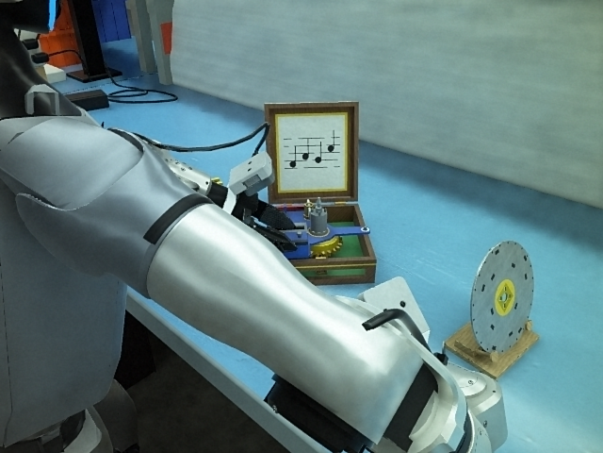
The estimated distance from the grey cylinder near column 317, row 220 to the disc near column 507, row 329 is 29.0 centimetres.
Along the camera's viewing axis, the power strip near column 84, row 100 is 135.0 centimetres out.
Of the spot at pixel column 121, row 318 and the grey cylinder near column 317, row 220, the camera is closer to the spot at pixel column 121, row 318.
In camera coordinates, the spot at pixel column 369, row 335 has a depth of 23.8 centimetres.
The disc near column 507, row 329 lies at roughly 57.7 centimetres from the camera.
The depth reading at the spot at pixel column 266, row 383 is 55.9 centimetres.
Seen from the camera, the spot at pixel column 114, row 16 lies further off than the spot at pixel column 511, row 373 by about 157.9 centimetres.
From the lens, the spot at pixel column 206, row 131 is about 123.5 centimetres away.
